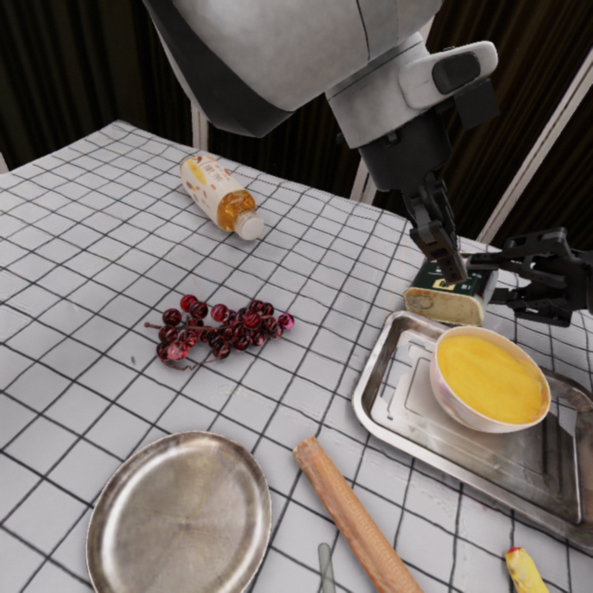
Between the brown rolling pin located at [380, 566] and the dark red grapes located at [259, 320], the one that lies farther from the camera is the dark red grapes.
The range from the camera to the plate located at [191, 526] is 29.1 centimetres.
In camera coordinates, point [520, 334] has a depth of 49.3 centimetres.
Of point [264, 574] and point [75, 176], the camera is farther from point [75, 176].
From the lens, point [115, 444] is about 32.7 centimetres away.
